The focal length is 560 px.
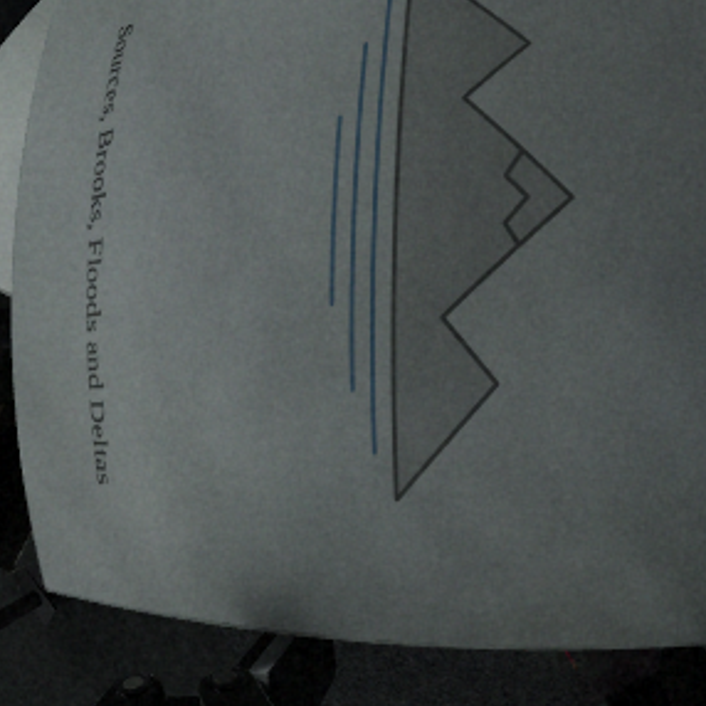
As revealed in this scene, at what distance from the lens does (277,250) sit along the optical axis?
0.359 feet

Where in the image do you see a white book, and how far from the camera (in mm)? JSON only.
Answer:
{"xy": [586, 90], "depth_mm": 91}

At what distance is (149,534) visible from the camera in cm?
12.1

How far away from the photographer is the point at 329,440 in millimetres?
107

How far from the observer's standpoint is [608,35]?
0.090 metres

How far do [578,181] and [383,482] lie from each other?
0.066 metres

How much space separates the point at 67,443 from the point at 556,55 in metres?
0.136

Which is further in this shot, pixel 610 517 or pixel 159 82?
pixel 159 82

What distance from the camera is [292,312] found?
109 millimetres

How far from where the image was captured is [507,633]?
0.098 m

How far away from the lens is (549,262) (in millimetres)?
94

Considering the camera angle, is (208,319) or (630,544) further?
(208,319)

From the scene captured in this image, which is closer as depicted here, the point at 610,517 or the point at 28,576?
the point at 610,517

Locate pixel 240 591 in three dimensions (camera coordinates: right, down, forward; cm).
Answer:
(-2.7, 5.0, 11.5)

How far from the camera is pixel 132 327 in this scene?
120 millimetres

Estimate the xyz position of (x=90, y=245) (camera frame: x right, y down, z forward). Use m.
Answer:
(-0.063, -0.027, 0.124)

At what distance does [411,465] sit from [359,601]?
0.031 meters
